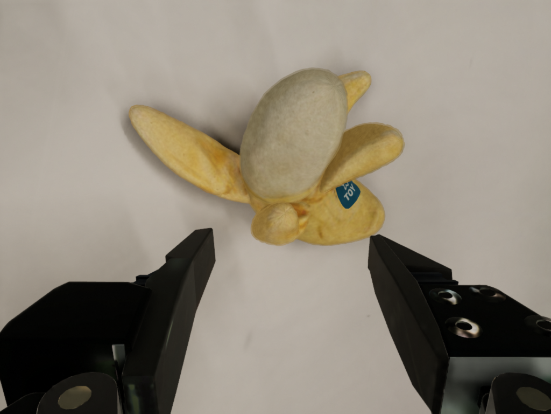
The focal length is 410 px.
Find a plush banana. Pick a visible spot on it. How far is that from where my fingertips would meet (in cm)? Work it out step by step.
Where the fingertips would meet: at (288, 245), depth ≈ 14.0 cm
Plush banana: at (298, 123), depth ≈ 14.8 cm
Forward = object depth − fingertip depth = 14.8 − 14.0 = 0.8 cm
Right of the fingertips ≈ 0.4 cm
Down from the fingertips ≈ -4.3 cm
Total distance = √(forward² + right² + down²) = √(0.8² + 0.4² + (-4.3)²) = 4.4 cm
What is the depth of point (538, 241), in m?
0.344
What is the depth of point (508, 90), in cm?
27.8
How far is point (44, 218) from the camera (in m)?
0.184
